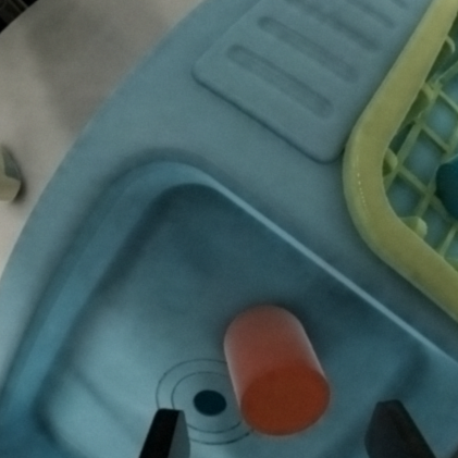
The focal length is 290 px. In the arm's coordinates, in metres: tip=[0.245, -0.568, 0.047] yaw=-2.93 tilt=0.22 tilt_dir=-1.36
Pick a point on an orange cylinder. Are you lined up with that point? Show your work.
Orange cylinder: pixel (291, 378)
Spot straight below the gripper: (276, 402)
Error right in the image ≈ 0.004 m
Error up in the image ≈ 0.010 m
Image right, in the arm's axes = (cos(yaw), sin(yaw)) = (cos(-2.93), sin(-2.93)) = (-0.978, -0.210)
Image up, in the arm's axes = (-sin(yaw), cos(yaw)) = (0.210, -0.978)
Move = error right × image right + error up × image up = 0.004 × (-0.978, -0.210) + 0.010 × (0.210, -0.978) = (-0.002, -0.011) m
Target = tip + move = (0.245, -0.568) + (-0.002, -0.011) = (0.243, -0.579) m
Distance to move = √((-0.002)² + (-0.011)²) = 0.011 m
Lined up (within 0.02 m)? 0.011 < 0.02, so yes
